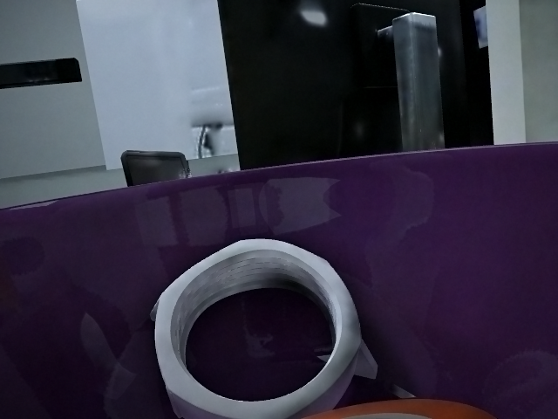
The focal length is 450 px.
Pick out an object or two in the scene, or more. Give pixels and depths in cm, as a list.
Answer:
- white plastic nut [199,283]: 13.2 cm

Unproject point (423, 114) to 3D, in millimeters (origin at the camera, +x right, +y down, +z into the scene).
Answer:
(202, -132, 628)

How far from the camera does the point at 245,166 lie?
589 mm

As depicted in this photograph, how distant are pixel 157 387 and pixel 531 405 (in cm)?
9.4

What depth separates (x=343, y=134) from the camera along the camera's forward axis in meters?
0.69

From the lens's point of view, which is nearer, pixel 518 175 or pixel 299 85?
pixel 518 175

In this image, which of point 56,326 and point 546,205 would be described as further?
point 56,326

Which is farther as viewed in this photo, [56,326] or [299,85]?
[299,85]

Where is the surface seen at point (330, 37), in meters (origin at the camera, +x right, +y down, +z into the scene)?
(0.073, -0.246, 0.641)

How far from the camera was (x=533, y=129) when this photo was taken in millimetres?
255

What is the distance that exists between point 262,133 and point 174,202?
0.46 metres

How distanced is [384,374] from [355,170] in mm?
62

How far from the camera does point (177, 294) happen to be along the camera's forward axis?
0.12m

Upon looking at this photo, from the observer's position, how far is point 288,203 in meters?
0.15

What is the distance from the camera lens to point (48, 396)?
0.364 ft

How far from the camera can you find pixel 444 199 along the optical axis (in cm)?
12.6

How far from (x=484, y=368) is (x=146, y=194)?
0.359ft

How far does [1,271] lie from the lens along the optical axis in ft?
0.38
